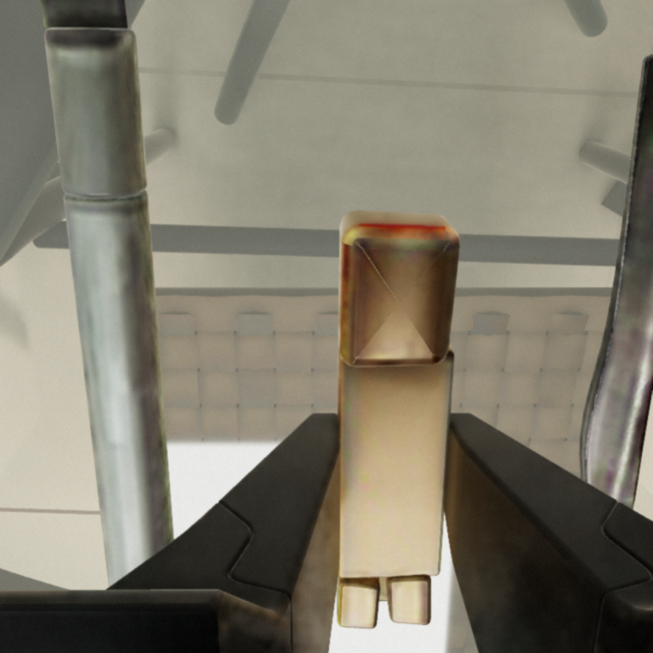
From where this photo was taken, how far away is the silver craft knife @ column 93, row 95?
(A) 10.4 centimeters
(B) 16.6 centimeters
A
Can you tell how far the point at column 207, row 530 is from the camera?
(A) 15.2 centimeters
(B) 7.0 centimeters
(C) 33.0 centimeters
B
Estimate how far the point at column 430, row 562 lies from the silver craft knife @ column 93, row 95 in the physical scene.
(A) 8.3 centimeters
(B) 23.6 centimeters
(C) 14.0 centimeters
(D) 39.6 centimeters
A
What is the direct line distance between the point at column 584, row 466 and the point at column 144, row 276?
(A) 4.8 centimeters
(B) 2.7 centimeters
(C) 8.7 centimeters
C
